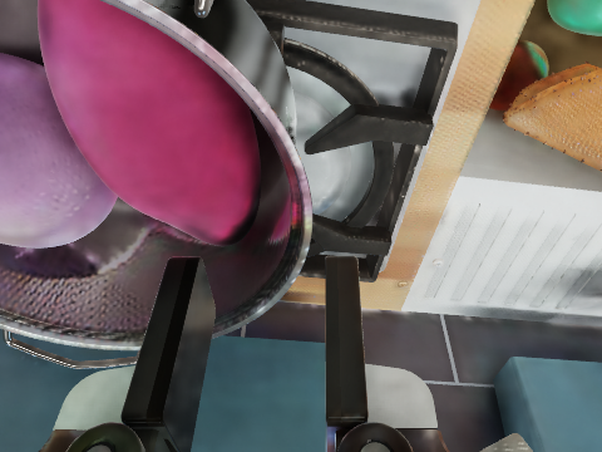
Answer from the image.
From the camera's viewpoint, is pixel (182,114) closer in than pixel (271,205)? Reply YES or NO. -> YES
From the camera's viewpoint, is pixel (113,315) closer in than pixel (136,413)? Reply YES or NO. -> NO
From the camera's viewpoint, is pixel (413,102) closer in than pixel (276,379)? Reply YES or NO. -> YES
How far is pixel (519,369) from me, looking through this camera? Roughly is fine. -> About 26 cm
Based on this photo, what's the distance between pixel (413,102) and pixel (271,205)? Roughly is fine. -> About 7 cm
